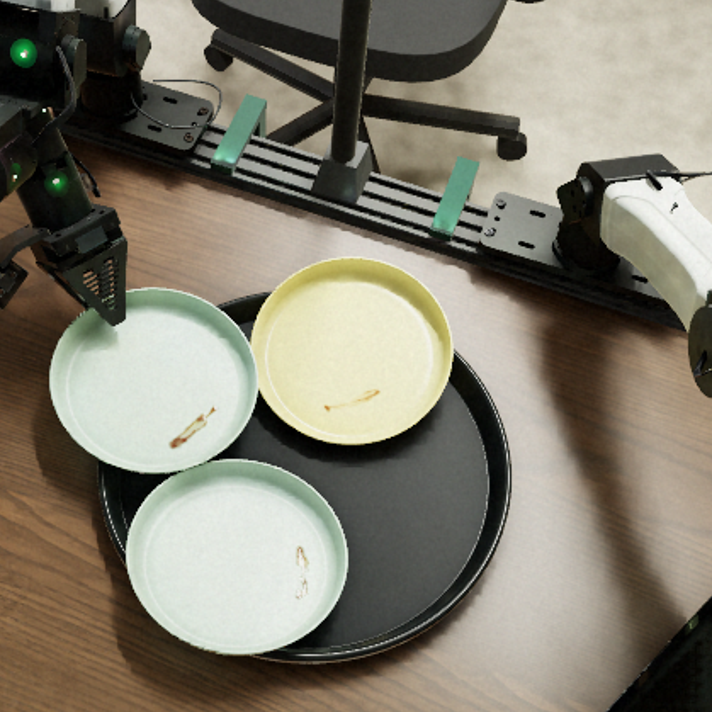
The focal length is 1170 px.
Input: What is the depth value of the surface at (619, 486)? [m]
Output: 1.056 meters.
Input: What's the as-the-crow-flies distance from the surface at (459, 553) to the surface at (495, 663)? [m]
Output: 0.099 meters.
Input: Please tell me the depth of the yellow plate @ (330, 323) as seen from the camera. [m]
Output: 1.100 meters.
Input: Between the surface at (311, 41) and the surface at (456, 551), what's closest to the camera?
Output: The surface at (456, 551).
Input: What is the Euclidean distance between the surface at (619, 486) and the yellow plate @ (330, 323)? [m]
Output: 0.301 meters.
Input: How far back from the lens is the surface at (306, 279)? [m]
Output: 1.109 meters.
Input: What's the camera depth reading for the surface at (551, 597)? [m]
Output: 0.997 meters.
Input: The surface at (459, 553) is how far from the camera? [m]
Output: 1.009 meters.
